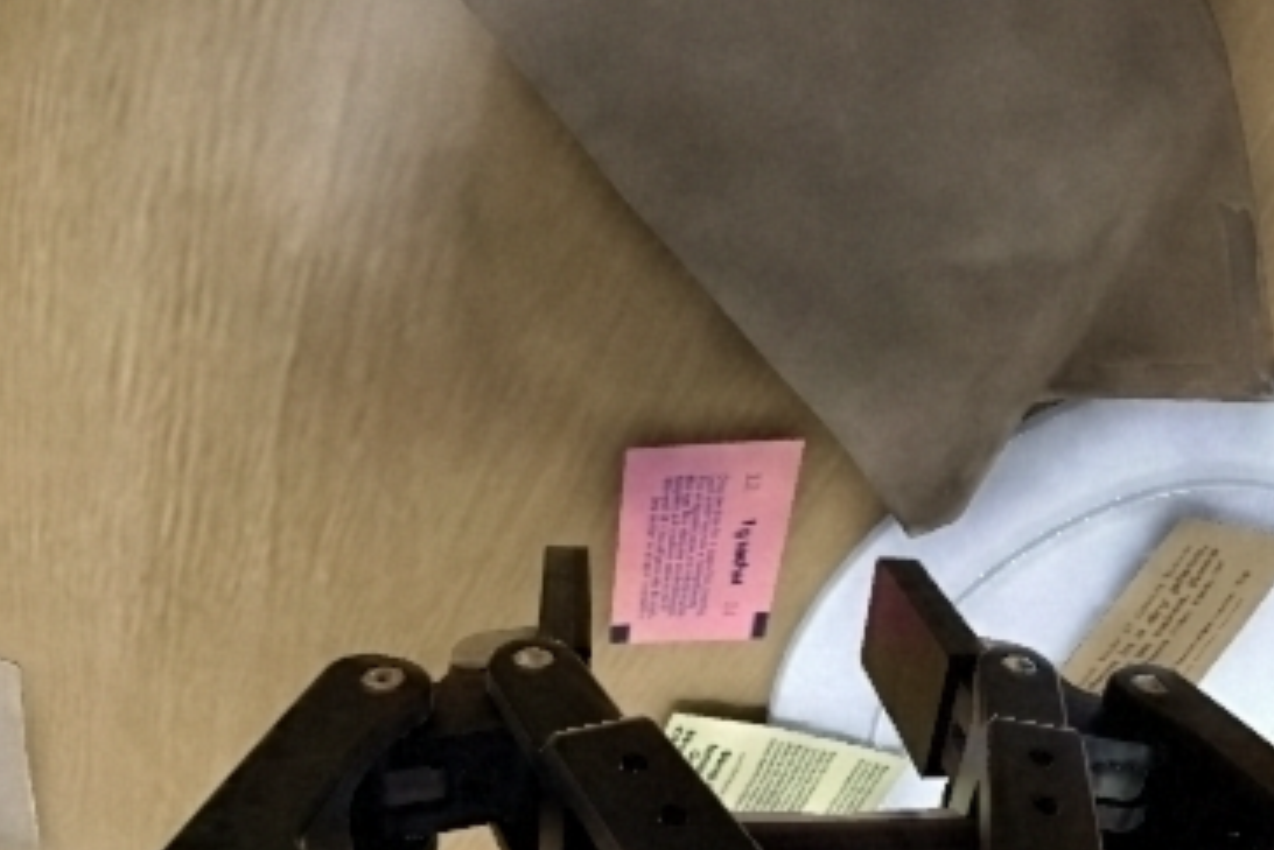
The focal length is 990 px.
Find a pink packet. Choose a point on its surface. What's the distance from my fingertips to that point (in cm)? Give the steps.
Where the fingertips would meet: at (727, 597), depth ≈ 17.3 cm
Pink packet: at (698, 564), depth ≈ 20.0 cm
Ahead = object depth - fingertip depth = 20.0 - 17.3 = 2.7 cm
Right of the fingertips ≈ -0.2 cm
Down from the fingertips ≈ -0.5 cm
Distance = √(ahead² + right² + down²) = √(2.7² + (-0.2)² + (-0.5)²) = 2.8 cm
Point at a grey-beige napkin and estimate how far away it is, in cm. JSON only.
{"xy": [1020, 159], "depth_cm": 14.2}
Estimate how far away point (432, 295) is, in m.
0.166
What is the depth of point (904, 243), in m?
0.152
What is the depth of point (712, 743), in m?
0.235
